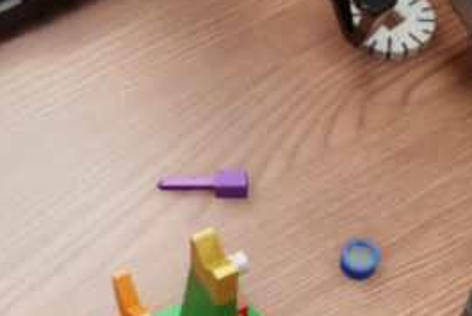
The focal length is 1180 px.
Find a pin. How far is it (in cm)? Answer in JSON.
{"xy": [236, 182], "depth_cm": 77.5}
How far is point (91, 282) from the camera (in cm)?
75.6
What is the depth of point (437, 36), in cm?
85.8
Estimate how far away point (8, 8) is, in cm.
83.1
